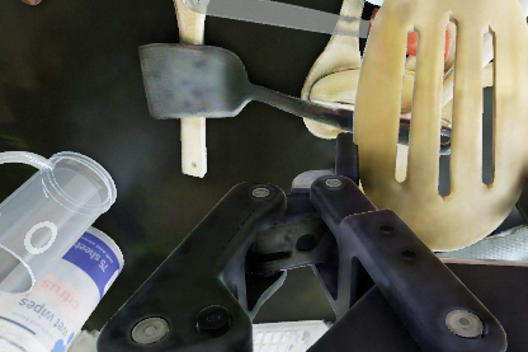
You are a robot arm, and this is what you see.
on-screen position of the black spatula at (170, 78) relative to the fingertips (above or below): above
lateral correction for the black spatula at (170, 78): left
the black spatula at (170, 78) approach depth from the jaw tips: 11.7 inches
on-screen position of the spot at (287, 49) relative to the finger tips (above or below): above
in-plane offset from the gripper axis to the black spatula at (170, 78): left by 8.3 inches / down by 2.1 inches
